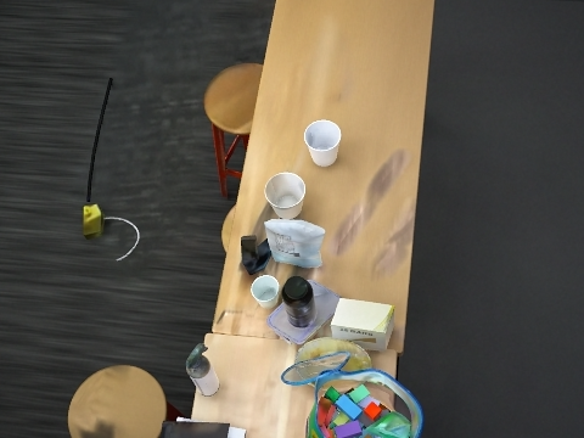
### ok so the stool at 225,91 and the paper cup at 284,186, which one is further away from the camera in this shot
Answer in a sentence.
Of the stool at 225,91 and the paper cup at 284,186, the more remote from the camera is the stool.

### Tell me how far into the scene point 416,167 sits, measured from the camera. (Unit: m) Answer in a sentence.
The camera depth at point 416,167 is 3.00 m.

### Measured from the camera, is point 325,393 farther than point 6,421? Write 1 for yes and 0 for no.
0

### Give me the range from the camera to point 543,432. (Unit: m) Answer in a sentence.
Point 543,432 sits 3.54 m from the camera.

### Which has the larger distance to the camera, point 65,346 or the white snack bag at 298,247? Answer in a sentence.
Comparing point 65,346 with the white snack bag at 298,247, the object at greater depth is point 65,346.

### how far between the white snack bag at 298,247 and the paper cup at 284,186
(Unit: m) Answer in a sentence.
The direct distance between the white snack bag at 298,247 and the paper cup at 284,186 works out to 0.30 m.

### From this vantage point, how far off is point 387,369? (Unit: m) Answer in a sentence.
Along the camera's viewing axis, point 387,369 is 2.67 m out.

